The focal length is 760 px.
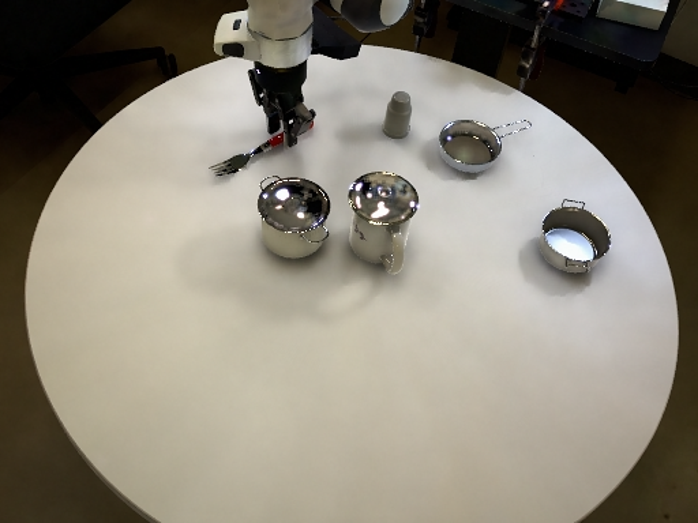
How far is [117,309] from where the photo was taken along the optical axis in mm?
997

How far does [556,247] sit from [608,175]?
0.188 meters

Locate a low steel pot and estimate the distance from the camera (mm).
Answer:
(573, 226), 1144 mm

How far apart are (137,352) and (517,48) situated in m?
1.990

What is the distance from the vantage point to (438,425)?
3.085ft

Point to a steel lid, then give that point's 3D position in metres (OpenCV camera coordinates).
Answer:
(383,202), at (0.046, -0.078, 1.004)

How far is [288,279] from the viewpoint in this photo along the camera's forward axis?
104.8 centimetres

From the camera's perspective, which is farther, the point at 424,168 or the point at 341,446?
the point at 424,168

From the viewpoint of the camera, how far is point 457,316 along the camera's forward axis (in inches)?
40.80

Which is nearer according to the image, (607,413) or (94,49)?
(607,413)

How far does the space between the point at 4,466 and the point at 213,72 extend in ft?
3.117

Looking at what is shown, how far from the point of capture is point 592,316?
105.6cm

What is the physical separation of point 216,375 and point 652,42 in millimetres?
879

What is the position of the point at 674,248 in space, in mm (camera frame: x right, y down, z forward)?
(901, -36, 2108)

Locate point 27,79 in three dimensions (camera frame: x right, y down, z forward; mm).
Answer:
(-872, -494, 2066)

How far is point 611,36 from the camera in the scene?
1245 mm

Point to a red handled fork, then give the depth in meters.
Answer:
(243, 158), 1.164 meters

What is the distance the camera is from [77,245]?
105.1cm

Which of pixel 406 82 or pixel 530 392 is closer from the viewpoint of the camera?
pixel 530 392

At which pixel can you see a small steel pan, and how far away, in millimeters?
(479, 154), 1220 millimeters

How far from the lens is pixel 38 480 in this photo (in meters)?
1.585
